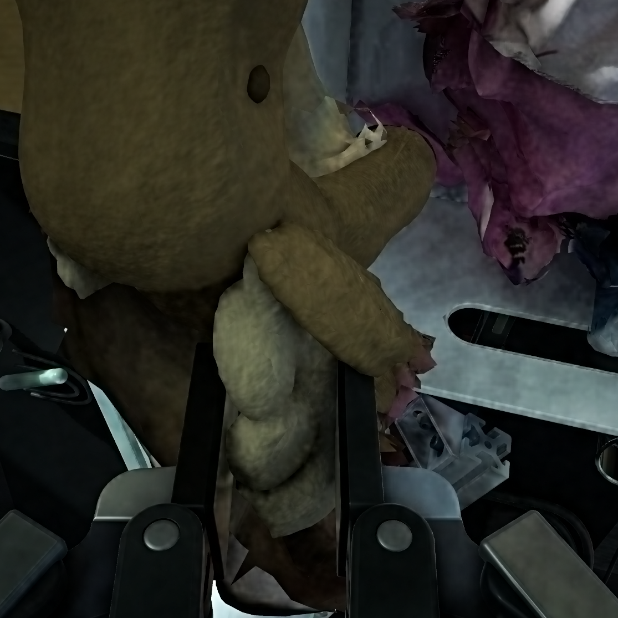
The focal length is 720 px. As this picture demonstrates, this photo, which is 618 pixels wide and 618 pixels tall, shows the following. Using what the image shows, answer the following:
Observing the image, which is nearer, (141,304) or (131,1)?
(131,1)

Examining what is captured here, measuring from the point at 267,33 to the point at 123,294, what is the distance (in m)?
0.080

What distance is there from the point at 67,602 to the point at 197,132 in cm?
6.9

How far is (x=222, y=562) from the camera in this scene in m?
0.120

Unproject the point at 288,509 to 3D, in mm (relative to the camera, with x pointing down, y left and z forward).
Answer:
(38, 4, 135)

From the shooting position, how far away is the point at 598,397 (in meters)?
0.337

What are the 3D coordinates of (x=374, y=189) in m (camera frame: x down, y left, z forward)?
(-0.030, -0.017, 0.182)

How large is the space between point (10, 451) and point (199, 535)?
753 millimetres

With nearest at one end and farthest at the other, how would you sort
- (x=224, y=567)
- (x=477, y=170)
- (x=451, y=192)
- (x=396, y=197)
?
(x=224, y=567) < (x=396, y=197) < (x=477, y=170) < (x=451, y=192)

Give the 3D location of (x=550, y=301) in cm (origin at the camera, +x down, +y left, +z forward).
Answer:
(-0.4, -12.8, 38.3)

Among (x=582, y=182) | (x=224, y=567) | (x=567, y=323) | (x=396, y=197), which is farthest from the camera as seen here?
(x=567, y=323)

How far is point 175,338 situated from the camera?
17.0 centimetres

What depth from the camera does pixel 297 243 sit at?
0.373ft

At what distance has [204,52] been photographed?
97mm

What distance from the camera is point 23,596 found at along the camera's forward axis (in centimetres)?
9.6

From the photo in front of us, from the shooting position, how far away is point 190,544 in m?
0.102

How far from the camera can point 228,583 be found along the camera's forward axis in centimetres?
13.7

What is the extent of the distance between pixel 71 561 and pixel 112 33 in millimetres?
75

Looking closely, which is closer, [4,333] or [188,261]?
[188,261]

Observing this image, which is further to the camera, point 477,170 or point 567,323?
point 567,323

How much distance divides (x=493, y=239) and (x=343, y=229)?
7.63 inches

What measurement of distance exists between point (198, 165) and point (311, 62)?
0.124 m

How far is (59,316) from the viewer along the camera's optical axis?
0.449ft
